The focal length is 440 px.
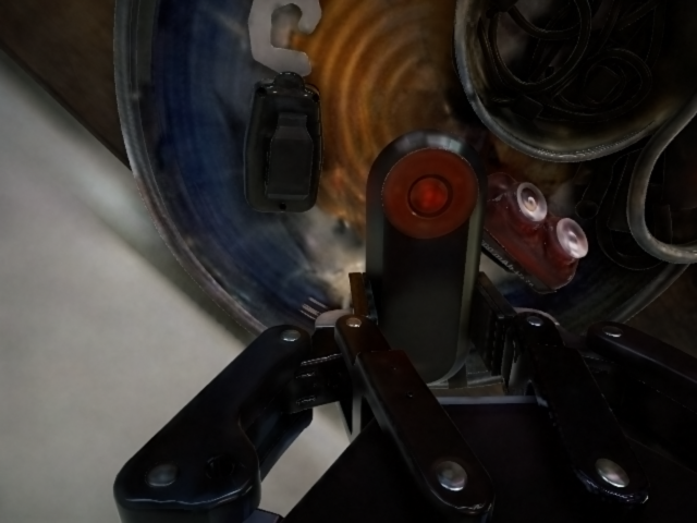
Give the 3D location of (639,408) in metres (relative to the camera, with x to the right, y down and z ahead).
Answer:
(0.075, 0.038, 0.112)

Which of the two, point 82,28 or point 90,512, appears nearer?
point 90,512

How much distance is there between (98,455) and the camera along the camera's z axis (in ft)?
0.47

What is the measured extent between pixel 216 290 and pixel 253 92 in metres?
0.10

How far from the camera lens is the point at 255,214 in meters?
0.23

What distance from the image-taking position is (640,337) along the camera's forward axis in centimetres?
11.3

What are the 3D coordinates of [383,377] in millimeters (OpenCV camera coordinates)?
(7, 24, 90)

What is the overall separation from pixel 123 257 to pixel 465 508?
0.619ft

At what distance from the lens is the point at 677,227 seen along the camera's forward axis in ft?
0.71

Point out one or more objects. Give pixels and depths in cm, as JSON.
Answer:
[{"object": "white hook", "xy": [260, 33], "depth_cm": 19.4}]

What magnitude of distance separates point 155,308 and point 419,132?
0.465 feet

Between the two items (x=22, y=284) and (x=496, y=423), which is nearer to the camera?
(x=496, y=423)

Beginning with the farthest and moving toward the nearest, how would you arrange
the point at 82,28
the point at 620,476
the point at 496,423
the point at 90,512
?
1. the point at 82,28
2. the point at 90,512
3. the point at 496,423
4. the point at 620,476

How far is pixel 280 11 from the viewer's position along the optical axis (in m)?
0.19

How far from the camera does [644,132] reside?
7.12 inches

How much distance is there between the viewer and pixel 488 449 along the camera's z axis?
0.269ft

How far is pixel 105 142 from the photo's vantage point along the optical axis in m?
0.24

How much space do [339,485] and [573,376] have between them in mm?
54
